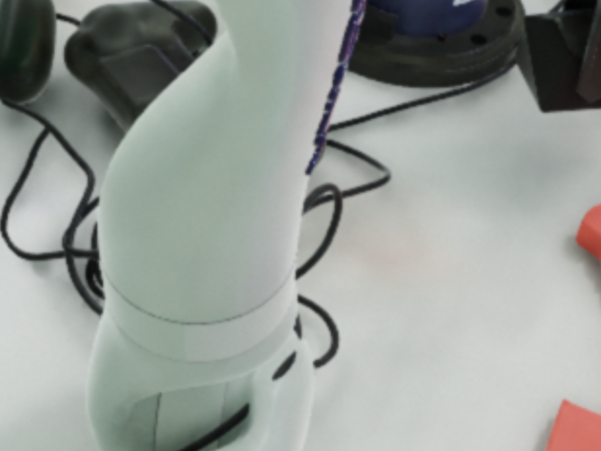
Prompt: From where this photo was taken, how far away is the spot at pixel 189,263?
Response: Approximately 14.5 in.

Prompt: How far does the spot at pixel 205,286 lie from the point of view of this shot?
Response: Approximately 15.0 in.

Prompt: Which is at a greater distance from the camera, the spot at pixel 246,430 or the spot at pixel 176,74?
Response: The spot at pixel 176,74.

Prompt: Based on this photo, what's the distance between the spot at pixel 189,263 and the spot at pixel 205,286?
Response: Approximately 0.6 in.

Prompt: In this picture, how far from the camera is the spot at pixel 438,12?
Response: Approximately 28.9 in.

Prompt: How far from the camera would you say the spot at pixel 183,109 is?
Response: Approximately 13.1 in.

